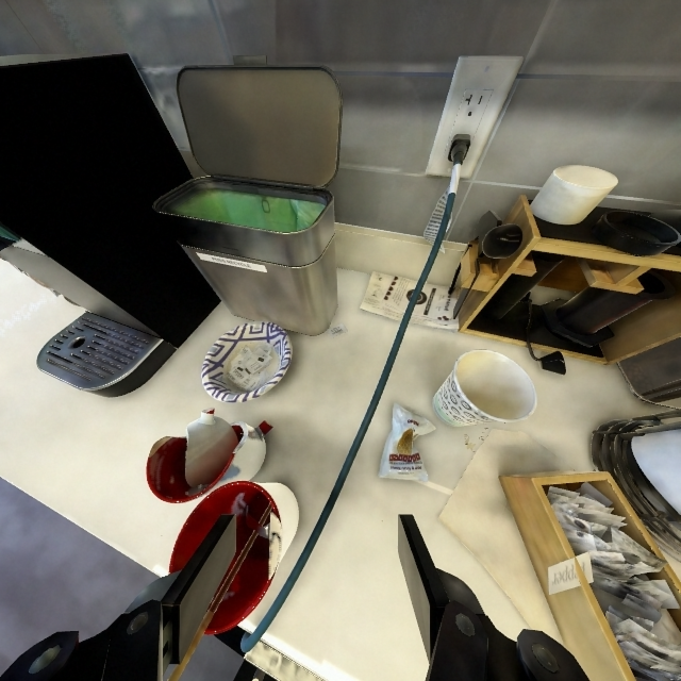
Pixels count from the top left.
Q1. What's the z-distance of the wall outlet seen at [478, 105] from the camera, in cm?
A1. It's about 26.1 cm away.

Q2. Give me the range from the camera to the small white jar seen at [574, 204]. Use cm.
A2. Somewhere near 24.2 cm.

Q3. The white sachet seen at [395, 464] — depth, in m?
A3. Close to 0.275 m.

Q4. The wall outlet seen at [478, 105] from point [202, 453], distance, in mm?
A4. ~550 mm

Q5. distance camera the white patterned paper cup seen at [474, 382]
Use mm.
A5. It's about 306 mm away.

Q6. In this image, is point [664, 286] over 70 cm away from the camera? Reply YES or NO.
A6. NO

